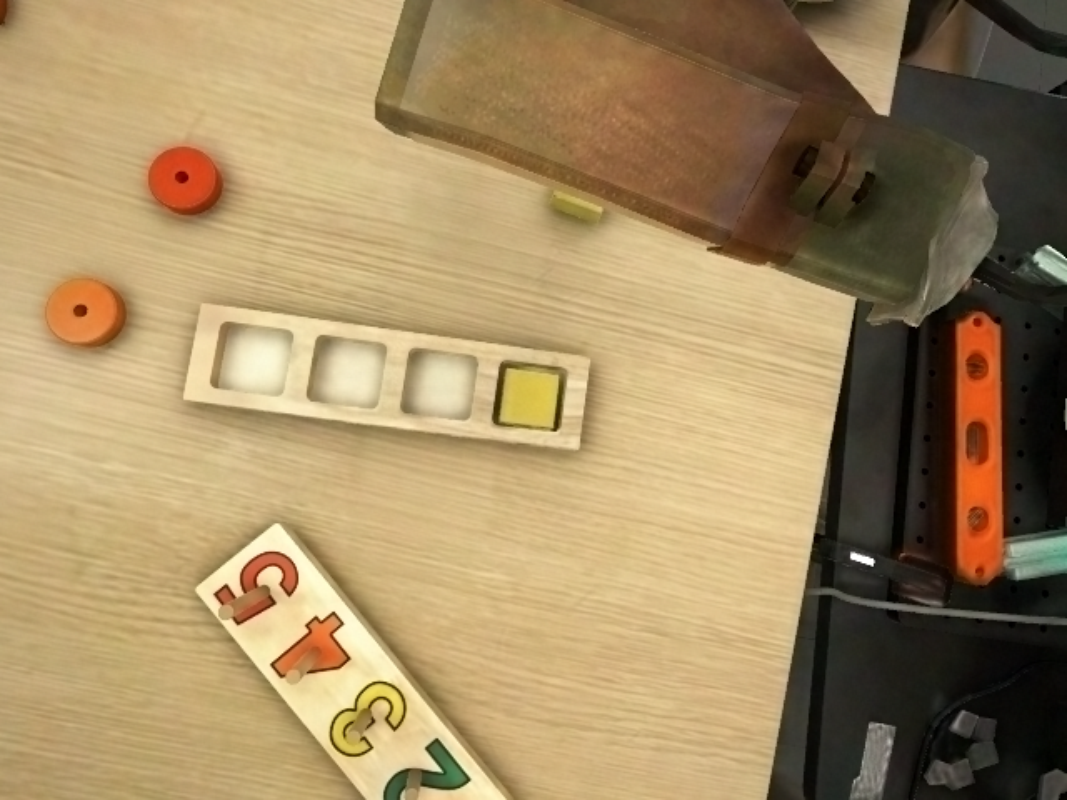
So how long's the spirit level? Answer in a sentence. The true length of the spirit level, not its pixel size, is 19.9cm.
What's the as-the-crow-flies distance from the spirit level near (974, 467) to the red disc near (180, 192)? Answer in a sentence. Between the spirit level near (974, 467) and the red disc near (180, 192), the distance is 55.1cm.
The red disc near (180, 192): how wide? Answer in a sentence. Width-wise, the red disc near (180, 192) comes in at 3.8cm.
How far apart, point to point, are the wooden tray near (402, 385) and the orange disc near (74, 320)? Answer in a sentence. The orange disc near (74, 320) lies at a distance from the wooden tray near (402, 385) of about 17.8cm.
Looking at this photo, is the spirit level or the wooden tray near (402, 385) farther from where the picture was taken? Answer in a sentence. Ranking the spirit level and the wooden tray near (402, 385) by depth, the farther comes out as the spirit level.
